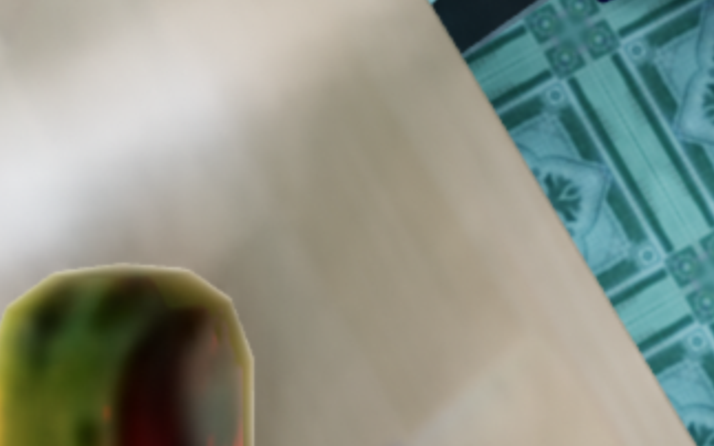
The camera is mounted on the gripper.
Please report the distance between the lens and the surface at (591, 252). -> approx. 28.5 inches
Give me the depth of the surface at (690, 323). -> approx. 29.4 inches
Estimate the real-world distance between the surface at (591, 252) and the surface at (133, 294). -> approx. 28.2 inches
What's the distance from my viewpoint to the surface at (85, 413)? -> approx. 1.9 inches
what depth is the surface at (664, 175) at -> approx. 29.2 inches
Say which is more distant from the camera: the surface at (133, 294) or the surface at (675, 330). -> the surface at (675, 330)
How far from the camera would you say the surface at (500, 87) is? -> approx. 27.6 inches
